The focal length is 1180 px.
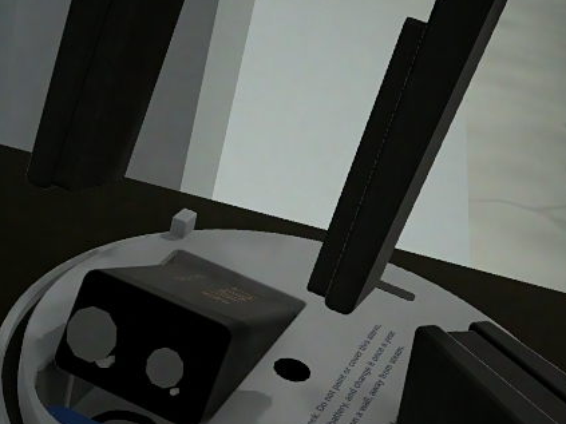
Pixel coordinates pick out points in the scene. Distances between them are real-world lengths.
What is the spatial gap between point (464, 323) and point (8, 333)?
3.30 inches

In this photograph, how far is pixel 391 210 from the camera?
6.38 inches

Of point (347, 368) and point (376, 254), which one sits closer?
point (376, 254)

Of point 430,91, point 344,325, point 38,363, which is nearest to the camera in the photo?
point 430,91

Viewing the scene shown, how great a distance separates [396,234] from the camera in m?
0.178

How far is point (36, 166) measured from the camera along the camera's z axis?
17.3 centimetres

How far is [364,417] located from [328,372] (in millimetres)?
12

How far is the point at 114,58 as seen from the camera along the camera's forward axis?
0.558 ft

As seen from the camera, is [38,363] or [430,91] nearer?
[430,91]

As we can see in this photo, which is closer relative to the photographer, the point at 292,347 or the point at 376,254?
the point at 376,254

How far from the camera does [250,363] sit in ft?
0.639

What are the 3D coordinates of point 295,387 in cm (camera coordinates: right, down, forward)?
(0.2, 2.8, 19.3)

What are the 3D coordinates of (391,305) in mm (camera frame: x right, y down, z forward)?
(20, 17, 221)

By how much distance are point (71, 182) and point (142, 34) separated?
0.082 ft

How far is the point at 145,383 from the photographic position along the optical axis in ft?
0.588

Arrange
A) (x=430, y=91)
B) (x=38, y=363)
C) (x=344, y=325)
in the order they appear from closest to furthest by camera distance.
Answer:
1. (x=430, y=91)
2. (x=38, y=363)
3. (x=344, y=325)

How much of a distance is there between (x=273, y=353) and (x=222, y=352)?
0.024 meters

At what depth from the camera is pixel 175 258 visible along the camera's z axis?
22.3 cm

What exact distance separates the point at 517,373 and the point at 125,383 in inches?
2.29

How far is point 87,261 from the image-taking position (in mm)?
211

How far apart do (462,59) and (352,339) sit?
6.7 centimetres

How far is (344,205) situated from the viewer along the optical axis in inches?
6.46

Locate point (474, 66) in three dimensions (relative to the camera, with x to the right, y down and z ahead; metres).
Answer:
(0.028, -0.022, 0.174)
